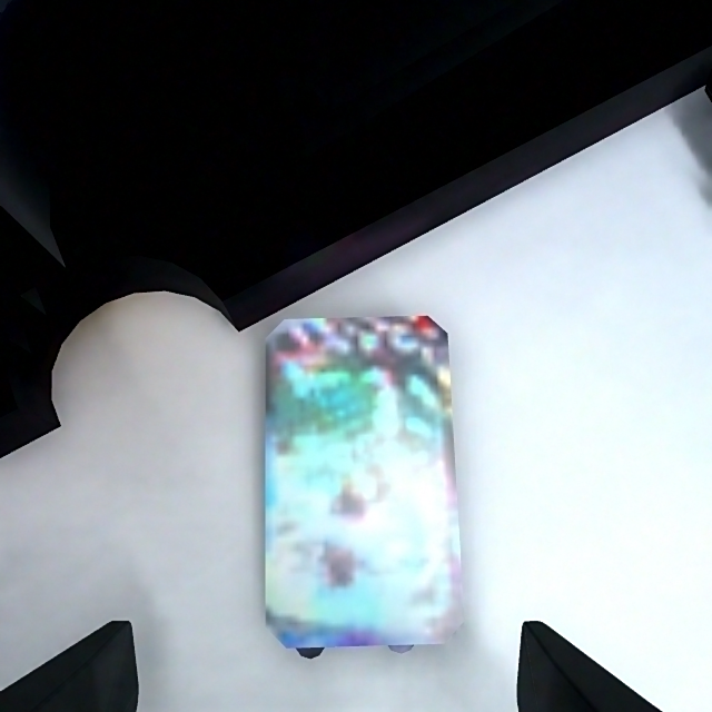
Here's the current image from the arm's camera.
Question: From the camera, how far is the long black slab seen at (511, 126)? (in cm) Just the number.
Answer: 17.0

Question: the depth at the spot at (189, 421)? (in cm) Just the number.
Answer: 17.9

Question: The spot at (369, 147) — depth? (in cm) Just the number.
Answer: 16.9

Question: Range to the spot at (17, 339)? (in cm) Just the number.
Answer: 15.2

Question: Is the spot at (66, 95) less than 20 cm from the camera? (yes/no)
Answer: yes

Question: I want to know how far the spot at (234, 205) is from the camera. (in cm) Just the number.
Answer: 16.6

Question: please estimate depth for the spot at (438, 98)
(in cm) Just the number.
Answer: 17.1

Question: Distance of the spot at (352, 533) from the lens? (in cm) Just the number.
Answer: 15.5

